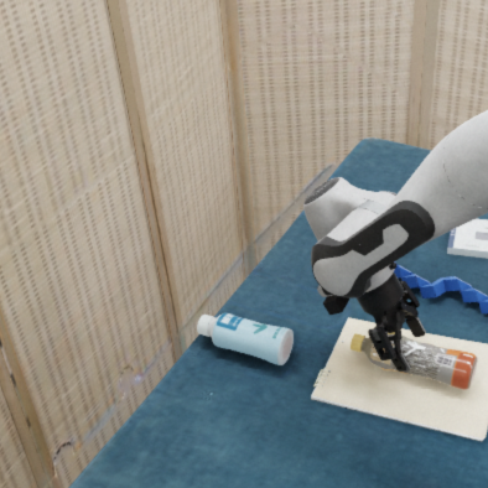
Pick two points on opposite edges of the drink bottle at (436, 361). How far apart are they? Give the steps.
Actual span: about 5.6 cm
Endpoints: (432, 378), (440, 346)
Span in pixels = sqrt((440 - 432)^2 + (378 - 346)^2) = 33 px
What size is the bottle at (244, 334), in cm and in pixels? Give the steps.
Actual span: about 15.4 cm
Endpoints: (209, 324), (291, 349)
Span in pixels = sqrt((291 - 209)^2 + (349 - 324)^2) = 86 px
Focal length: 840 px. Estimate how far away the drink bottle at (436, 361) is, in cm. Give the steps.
Distance = focal length * actual span / span in pixels = 840 * 5.6 / 33 = 142.5 cm
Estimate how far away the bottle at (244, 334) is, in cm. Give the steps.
Distance = focal length * actual span / span in pixels = 840 * 15.4 / 86 = 150.4 cm
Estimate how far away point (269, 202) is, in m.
2.49
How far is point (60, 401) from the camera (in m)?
1.86
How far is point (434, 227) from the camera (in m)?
1.05
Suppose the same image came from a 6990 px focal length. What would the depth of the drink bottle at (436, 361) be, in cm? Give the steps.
Distance = focal length * actual span / span in pixels = 6990 * 5.6 / 33 = 1186.2 cm
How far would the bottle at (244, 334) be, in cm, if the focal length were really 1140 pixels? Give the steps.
Distance = focal length * actual span / span in pixels = 1140 * 15.4 / 86 = 204.1 cm
